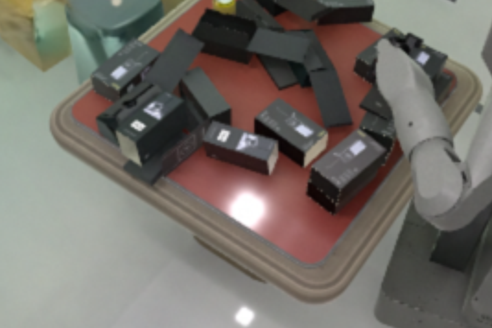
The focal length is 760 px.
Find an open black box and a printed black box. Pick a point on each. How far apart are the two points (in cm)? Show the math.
Open black box: pixel (244, 43), depth ~ 217.0 cm
Printed black box: pixel (306, 139), depth ~ 201.5 cm
Difference across the image ~ 33.5 cm
Depth difference = 217.0 - 201.5 = 15.5 cm
Total distance = sqrt(difference across the image**2 + depth difference**2) = sqrt(33.5**2 + 15.5**2) = 36.9 cm
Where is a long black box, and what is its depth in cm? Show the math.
Location: (332, 111)
Edges: (300, 87), (335, 69)
Apparent span = sqrt((335 - 300)**2 + (87 - 69)**2) = 39 px
True span ~ 11.4 cm
Distance = focal length * true span / apparent span = 760 * 11.4 / 39 = 222.2 cm
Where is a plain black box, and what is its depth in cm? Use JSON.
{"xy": [212, 104], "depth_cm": 201.7}
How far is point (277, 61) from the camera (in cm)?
224.6
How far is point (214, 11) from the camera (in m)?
2.207
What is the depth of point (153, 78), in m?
2.068
